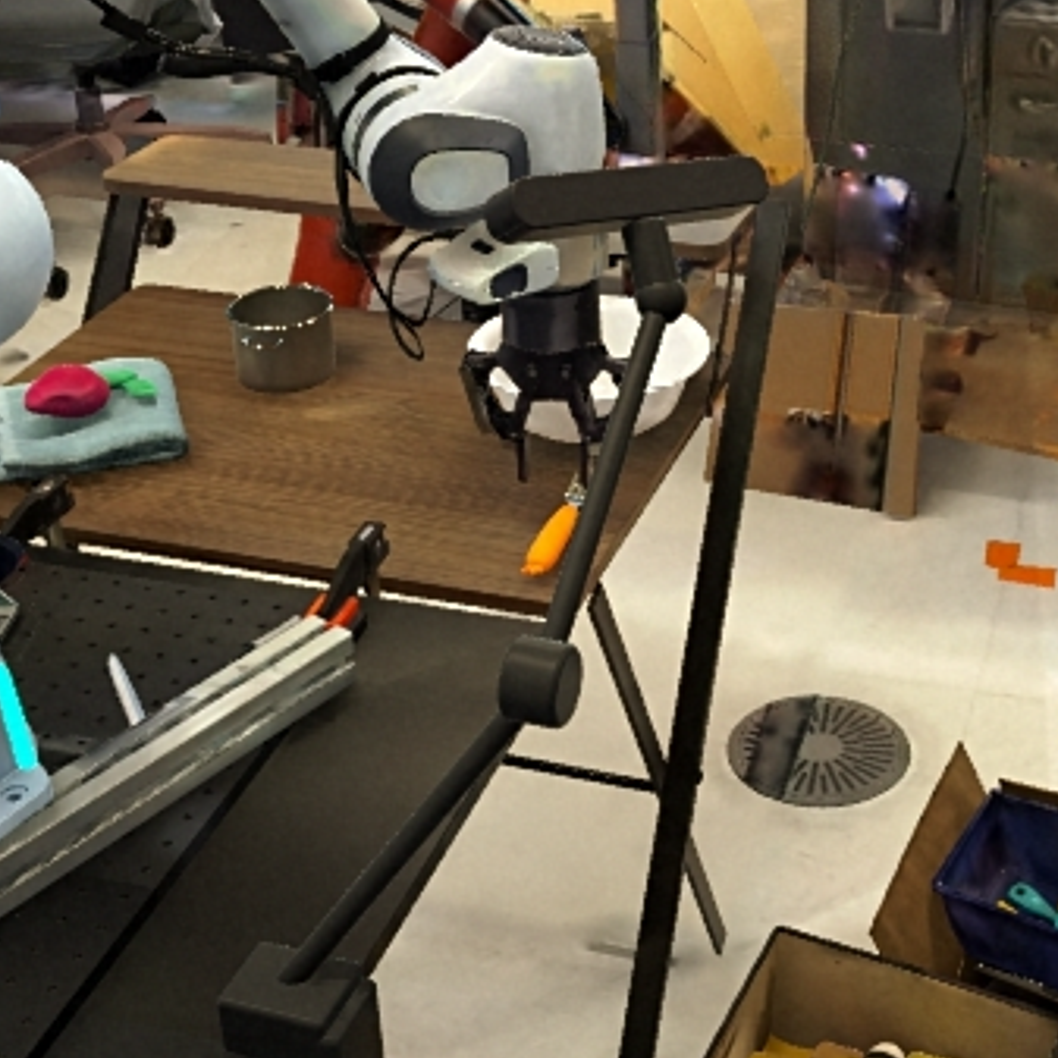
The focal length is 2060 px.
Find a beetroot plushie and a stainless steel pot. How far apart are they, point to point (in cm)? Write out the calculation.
Beetroot plushie: at (83, 387), depth ≈ 174.1 cm
Stainless steel pot: at (290, 315), depth ≈ 192.0 cm
Gap in the image plane ≈ 15.3 cm
Depth gap = 192.0 - 174.1 = 17.9 cm
Straight-line distance = √(gap in the image plane² + depth gap²) = √(15.3² + 17.9²) = 23.5 cm
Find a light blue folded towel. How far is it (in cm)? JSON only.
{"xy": [105, 437], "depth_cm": 172.0}
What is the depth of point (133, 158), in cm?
203.3
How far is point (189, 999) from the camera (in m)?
1.13
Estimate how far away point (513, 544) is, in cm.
161.7
